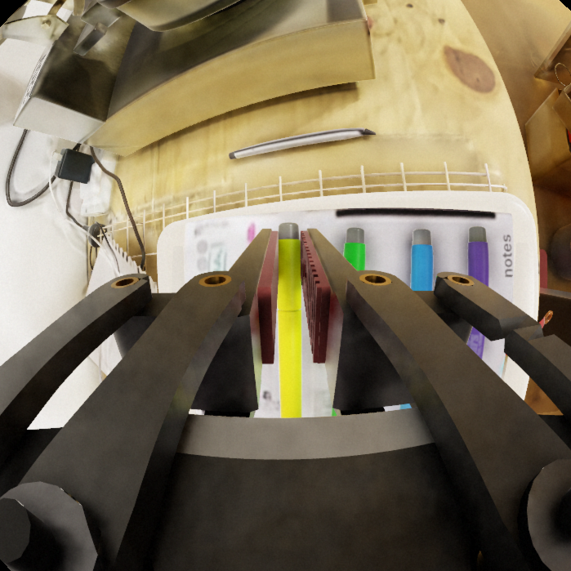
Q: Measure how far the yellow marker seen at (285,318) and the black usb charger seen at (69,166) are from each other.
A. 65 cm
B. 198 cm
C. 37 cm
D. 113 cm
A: C
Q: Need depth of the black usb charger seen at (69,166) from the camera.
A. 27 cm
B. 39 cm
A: A
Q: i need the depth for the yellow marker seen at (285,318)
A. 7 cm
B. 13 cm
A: B
